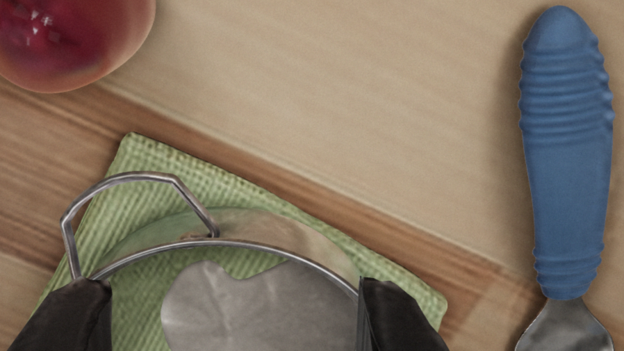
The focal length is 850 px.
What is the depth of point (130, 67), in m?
0.226
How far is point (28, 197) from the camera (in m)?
0.242
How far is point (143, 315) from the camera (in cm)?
24.8
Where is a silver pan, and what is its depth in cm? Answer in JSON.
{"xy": [299, 297], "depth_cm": 24.6}
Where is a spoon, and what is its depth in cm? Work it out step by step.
Pixel: (580, 190)
Edge pixels: (528, 178), (610, 178)
Size in the image = 610 − 528 = 82 px
True size ≈ 2.1 cm
Distance = focal length × true size ÷ size in the image = 850 × 2.1 ÷ 82 = 21.8 cm
